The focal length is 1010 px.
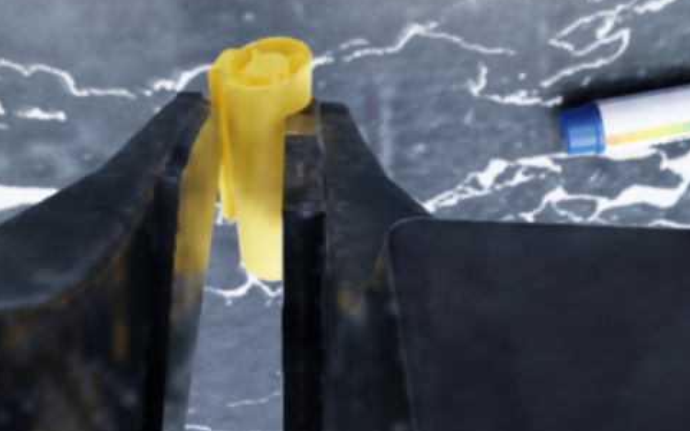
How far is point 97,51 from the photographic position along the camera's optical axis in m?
0.186

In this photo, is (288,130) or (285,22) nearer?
(288,130)

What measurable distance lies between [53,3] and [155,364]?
0.307ft

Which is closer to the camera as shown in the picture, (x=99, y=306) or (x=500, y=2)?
(x=99, y=306)

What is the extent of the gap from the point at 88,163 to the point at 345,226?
0.407 ft

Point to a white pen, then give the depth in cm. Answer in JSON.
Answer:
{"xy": [676, 119], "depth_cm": 19.7}

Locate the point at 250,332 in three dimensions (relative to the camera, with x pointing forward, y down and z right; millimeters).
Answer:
(251, 29, -23)

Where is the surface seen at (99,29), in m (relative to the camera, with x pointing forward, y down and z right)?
(0.182, -0.034, -0.045)

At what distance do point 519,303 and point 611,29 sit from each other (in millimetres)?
168

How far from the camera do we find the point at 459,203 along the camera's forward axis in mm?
223

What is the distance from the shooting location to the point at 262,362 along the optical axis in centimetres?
26.1

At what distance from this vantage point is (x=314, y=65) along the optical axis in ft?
0.631

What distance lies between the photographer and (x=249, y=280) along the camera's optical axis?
0.237 m

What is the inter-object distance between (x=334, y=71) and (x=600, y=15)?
5.1 cm

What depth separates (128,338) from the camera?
9.7 centimetres

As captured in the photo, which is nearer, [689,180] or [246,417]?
[689,180]

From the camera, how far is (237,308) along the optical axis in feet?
0.800

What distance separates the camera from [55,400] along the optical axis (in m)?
0.070
